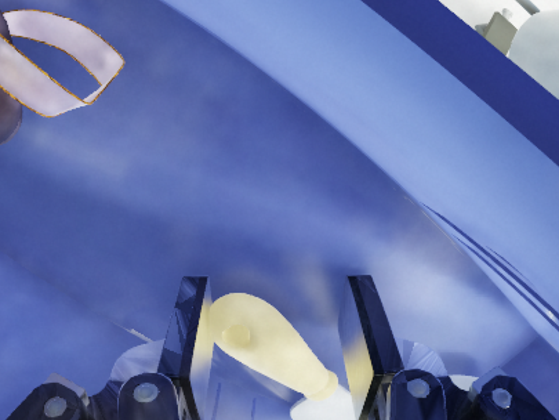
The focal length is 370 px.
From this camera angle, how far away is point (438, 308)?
0.115m

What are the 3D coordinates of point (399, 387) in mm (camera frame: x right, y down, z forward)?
(24, 35, 64)

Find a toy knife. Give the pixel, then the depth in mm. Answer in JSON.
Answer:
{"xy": [256, 322], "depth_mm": 98}

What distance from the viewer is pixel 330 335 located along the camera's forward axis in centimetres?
11.7

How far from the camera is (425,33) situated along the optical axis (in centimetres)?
1.8

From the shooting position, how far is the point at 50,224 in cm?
9.3

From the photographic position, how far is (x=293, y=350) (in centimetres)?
10.5

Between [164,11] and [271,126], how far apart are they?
0.037 m

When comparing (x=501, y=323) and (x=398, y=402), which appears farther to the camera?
(x=501, y=323)

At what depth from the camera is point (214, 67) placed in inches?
3.06

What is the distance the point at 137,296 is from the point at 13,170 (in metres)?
0.054

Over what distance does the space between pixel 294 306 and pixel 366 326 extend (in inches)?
1.22

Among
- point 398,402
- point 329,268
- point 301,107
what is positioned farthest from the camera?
point 329,268

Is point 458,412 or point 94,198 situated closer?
point 458,412

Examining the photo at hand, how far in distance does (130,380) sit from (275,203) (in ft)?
0.180

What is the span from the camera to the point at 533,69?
6.9cm

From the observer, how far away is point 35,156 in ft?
0.274

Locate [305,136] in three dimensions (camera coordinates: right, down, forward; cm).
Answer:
(0.6, -1.8, 8.6)
